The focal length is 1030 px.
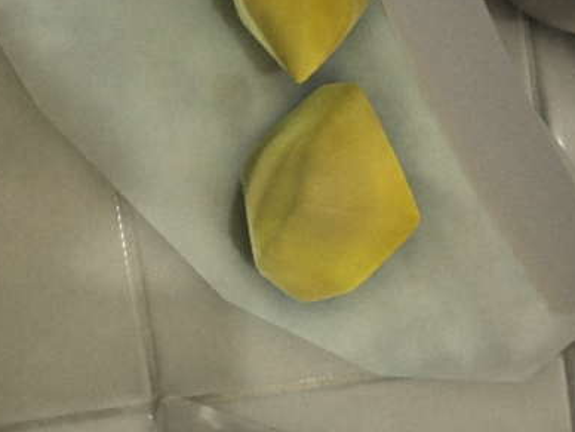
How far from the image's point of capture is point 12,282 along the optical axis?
275 millimetres

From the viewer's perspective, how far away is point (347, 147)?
252mm

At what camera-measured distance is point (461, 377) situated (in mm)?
285

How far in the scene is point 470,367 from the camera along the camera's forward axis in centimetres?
28.5

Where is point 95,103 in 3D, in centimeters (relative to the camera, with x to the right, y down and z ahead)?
(-5.1, -3.0, 26.8)

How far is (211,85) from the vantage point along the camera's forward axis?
27.0 centimetres

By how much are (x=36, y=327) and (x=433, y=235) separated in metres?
0.110

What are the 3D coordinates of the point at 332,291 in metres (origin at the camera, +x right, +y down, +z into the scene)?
(0.011, 0.019, 0.260)

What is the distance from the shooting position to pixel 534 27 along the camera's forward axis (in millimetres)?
277

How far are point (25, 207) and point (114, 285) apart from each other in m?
0.032

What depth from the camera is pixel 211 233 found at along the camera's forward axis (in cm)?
27.5

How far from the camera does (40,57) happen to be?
26.6cm

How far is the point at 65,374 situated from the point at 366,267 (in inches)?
3.50

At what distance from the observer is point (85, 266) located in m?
0.275

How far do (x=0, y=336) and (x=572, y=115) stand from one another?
165 mm

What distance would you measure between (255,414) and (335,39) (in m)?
0.105

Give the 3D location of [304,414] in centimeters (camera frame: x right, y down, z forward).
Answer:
(0.4, 5.4, 28.5)
